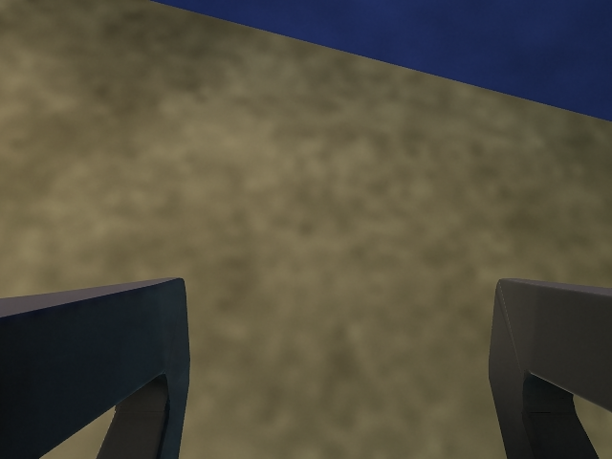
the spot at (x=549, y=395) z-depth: 83 mm.
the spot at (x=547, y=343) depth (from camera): 75 mm.
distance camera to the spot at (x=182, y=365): 92 mm.
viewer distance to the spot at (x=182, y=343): 92 mm.
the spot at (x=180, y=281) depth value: 90 mm.
